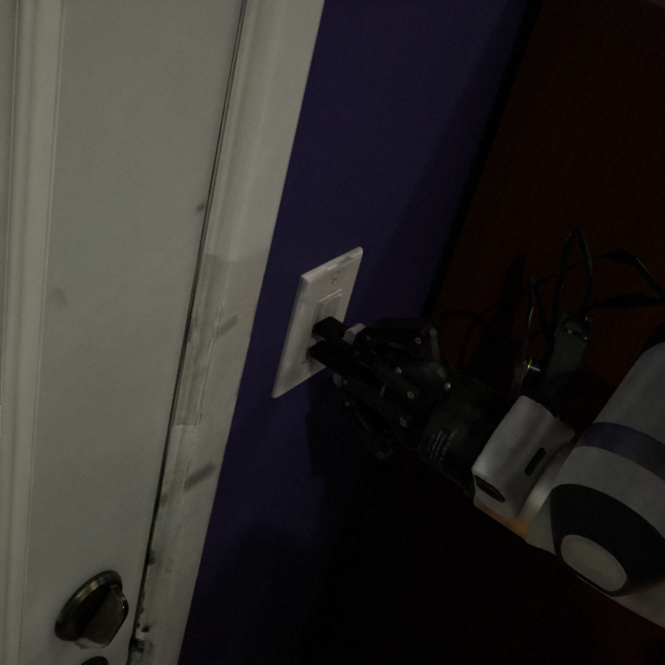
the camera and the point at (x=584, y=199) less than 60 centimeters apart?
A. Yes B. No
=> B.
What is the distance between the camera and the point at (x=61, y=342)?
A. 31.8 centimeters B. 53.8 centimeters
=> B.
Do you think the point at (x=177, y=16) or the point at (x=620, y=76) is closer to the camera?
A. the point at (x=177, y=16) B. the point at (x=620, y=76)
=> A.
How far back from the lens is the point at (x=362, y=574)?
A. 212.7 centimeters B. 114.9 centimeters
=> B.
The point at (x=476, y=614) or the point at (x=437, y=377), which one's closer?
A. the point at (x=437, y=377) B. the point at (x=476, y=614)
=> A.
